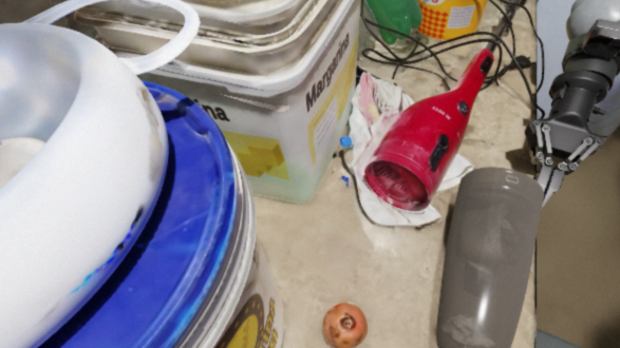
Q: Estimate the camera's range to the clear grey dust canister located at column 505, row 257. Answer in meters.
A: 0.367
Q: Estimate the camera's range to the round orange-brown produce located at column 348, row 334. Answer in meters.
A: 0.382
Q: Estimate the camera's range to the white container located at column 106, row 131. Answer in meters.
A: 0.158
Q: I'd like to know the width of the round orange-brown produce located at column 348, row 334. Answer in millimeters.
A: 51
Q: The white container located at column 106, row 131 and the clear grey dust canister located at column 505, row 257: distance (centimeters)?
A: 36.8
